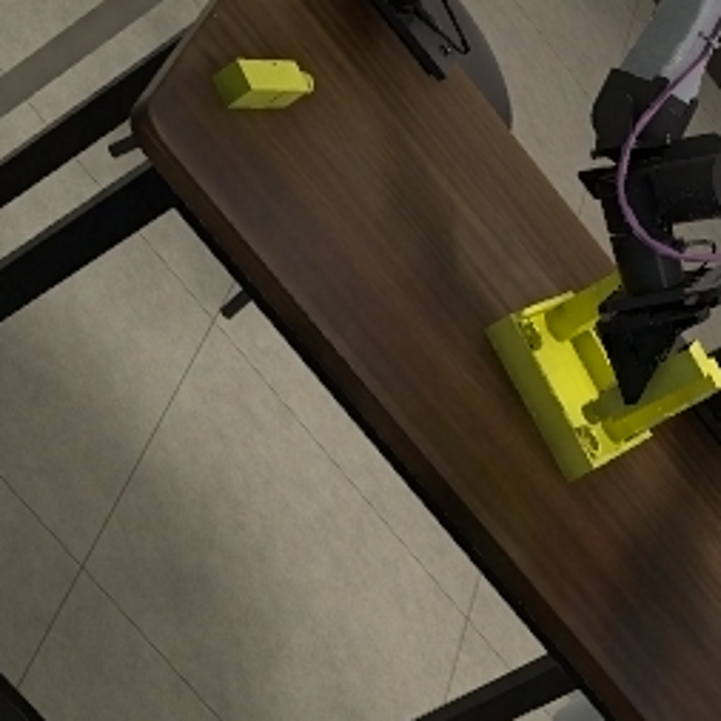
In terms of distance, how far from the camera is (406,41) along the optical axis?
2.295 meters

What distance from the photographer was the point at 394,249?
2.060 metres

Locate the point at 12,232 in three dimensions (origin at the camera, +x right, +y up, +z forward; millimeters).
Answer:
(-450, 166, 2932)

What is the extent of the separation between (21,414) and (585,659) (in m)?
1.002

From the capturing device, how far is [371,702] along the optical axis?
10.127ft

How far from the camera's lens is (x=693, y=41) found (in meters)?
2.029

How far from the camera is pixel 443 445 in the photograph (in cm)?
195.4

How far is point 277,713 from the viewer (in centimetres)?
290.1

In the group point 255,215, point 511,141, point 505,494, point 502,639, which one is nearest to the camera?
point 255,215

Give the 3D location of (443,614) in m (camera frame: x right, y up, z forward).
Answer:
(0.121, -0.371, 3.350)

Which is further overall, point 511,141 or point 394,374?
point 511,141

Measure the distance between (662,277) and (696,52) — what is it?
0.206 m

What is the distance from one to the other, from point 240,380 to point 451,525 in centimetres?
122.4

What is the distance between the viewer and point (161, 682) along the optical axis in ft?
8.987

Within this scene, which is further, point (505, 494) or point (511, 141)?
point (511, 141)

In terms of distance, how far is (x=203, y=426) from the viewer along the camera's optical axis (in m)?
3.076

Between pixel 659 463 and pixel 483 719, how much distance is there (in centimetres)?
55.2

